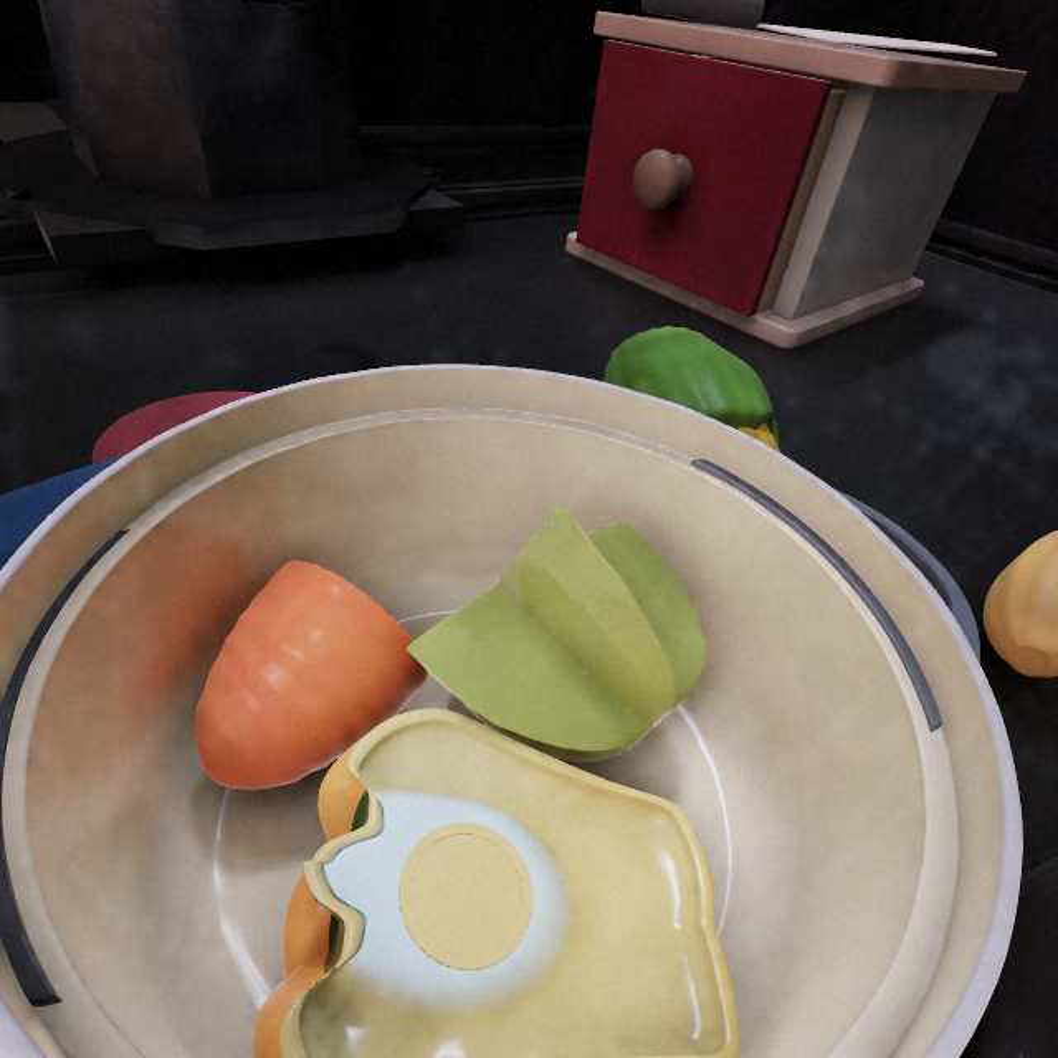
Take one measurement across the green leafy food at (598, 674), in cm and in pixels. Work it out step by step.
Actual size ≈ 3.5 cm
Endpoints: (506, 573), (649, 730)
Size in pixels = √((649 - 506)² + (730 - 573)²) = 212 px
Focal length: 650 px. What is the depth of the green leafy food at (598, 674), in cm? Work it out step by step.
Distance from the camera = focal length · actual size / size in pixels = 650 · 3.5 / 212 = 10.7 cm
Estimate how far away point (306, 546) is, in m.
0.127
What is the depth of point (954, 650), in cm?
8.1
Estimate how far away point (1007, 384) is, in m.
0.293
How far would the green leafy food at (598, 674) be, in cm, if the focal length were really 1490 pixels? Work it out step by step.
Distance from the camera = focal length · actual size / size in pixels = 1490 · 3.5 / 212 = 24.6 cm
